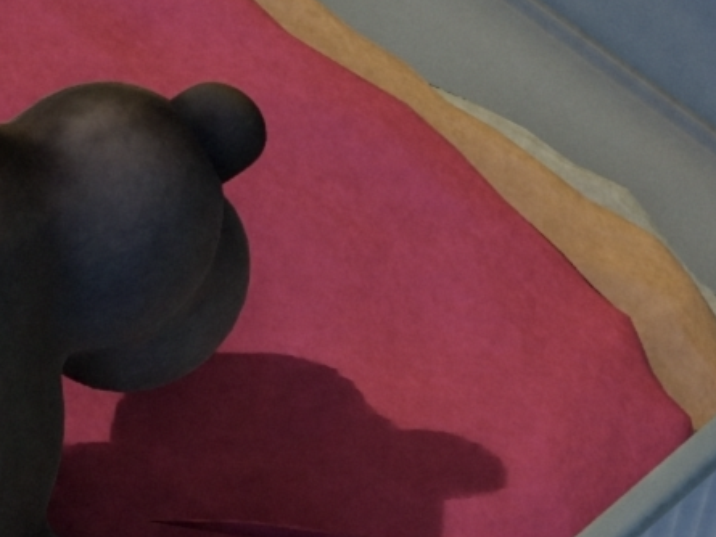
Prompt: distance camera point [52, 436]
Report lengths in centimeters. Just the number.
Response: 89.6

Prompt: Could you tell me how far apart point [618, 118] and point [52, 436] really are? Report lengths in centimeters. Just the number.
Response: 22.0

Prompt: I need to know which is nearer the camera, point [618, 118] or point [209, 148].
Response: point [209, 148]

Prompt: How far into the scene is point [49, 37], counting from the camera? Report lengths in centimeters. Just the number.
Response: 99.7

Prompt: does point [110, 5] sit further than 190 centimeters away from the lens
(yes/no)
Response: No.

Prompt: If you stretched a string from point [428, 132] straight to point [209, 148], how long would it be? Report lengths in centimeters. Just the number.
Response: 9.6

